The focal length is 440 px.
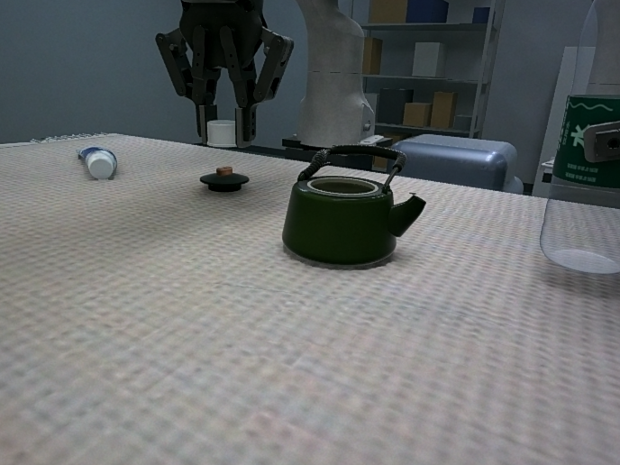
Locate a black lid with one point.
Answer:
(227, 181)

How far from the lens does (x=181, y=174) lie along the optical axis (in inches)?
24.81

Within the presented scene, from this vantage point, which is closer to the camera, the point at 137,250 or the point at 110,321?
the point at 110,321

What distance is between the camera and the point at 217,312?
27.2 centimetres

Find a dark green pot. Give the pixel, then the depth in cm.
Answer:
[329, 225], 33.2 cm

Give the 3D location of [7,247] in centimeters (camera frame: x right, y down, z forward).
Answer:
(-24.2, 1.2, 35.5)

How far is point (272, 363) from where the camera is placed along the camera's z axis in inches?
8.87

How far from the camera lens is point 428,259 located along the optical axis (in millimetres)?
366

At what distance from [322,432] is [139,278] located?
0.186 metres

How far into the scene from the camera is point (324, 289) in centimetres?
30.7

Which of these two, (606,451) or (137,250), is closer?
(606,451)

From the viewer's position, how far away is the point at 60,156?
0.716m

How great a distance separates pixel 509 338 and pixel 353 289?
10.3 cm

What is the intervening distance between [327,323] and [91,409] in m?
0.130

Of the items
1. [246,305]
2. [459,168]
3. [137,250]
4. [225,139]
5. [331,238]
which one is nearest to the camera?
[246,305]

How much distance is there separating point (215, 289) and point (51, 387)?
0.382 ft

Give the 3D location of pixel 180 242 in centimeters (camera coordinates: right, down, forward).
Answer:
(-11.1, 0.9, 38.0)

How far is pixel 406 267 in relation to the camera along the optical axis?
350 mm

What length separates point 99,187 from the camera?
0.541 m
